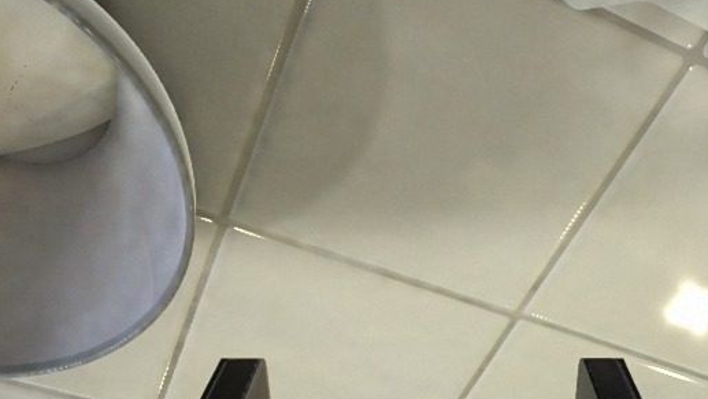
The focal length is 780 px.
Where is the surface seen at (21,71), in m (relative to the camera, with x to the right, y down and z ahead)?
(-0.090, -0.034, 0.228)

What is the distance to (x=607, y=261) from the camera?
0.888 ft

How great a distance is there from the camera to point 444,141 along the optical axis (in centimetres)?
24.8

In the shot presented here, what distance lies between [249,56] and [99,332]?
89mm

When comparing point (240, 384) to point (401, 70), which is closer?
point (240, 384)

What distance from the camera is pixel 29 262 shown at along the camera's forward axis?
0.246m

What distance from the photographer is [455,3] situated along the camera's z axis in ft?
0.736

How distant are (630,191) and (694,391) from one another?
0.352 feet

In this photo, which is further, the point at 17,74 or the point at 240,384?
the point at 17,74

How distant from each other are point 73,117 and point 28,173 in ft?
0.088

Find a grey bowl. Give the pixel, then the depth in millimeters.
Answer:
[111,251], 238 millimeters

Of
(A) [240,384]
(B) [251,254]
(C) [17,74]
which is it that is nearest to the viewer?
(A) [240,384]

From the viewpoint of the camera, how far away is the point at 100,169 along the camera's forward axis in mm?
249

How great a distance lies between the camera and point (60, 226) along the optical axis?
9.80 inches

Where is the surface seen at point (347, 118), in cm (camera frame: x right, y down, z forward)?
(-0.1, -2.5, 24.5)

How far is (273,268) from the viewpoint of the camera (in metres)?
0.278

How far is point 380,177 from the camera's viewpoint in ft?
0.841

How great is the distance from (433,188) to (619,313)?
0.298ft
